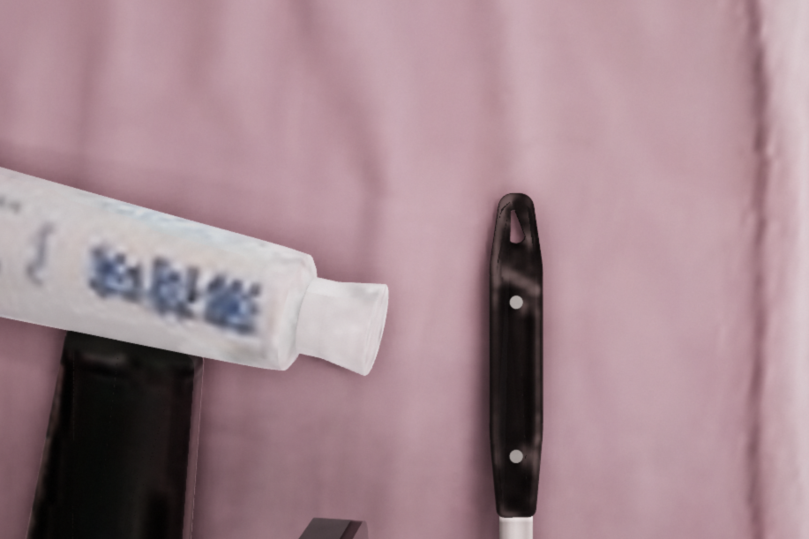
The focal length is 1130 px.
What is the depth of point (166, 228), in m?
0.32
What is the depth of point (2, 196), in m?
0.33
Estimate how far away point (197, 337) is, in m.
0.32
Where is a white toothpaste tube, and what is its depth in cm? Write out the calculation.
Position in the image: (203, 292)
Edges: (120, 340), (150, 209)
Span in pixels = √((150 − 120)² + (340 − 209)²) = 134 px
Real span ≈ 3.9 cm
Distance from the camera = focal length × real span ÷ span in pixels = 1130 × 3.9 ÷ 134 = 32.9 cm
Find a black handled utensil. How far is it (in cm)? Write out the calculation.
Position in the image: (526, 283)
Edges: (488, 403), (543, 403)
Span in pixels = 543 − 488 = 55 px
Real span ≈ 1.6 cm
Distance from the camera = focal length × real span ÷ span in pixels = 1130 × 1.6 ÷ 55 = 32.9 cm
